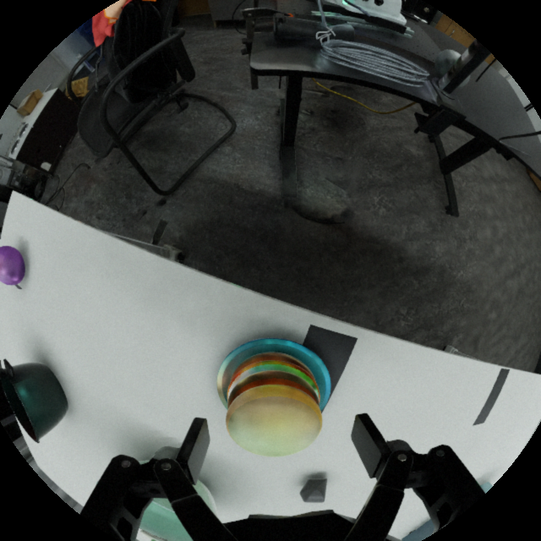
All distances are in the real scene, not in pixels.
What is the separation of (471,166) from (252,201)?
66.22 inches

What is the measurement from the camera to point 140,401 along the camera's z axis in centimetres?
17.4

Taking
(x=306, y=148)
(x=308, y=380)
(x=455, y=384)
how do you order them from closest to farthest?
1. (x=308, y=380)
2. (x=455, y=384)
3. (x=306, y=148)

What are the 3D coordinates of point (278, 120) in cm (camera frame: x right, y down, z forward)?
(4.4, -82.5, 97.4)

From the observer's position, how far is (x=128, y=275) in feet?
0.575

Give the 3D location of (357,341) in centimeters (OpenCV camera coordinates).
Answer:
(7.9, 6.4, 17.4)

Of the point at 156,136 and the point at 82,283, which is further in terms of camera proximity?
the point at 156,136

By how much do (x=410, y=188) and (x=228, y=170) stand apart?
100.1 centimetres

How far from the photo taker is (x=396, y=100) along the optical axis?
0.975 metres

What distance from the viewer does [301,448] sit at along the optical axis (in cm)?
10.6

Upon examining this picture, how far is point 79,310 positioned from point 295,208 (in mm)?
925

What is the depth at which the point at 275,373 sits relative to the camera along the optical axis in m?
0.129

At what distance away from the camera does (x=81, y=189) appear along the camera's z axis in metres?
0.976

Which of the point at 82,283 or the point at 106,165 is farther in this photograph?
the point at 106,165

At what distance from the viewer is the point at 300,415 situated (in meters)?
0.105

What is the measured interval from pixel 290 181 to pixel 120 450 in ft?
3.300

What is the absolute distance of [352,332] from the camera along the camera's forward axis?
0.174 metres
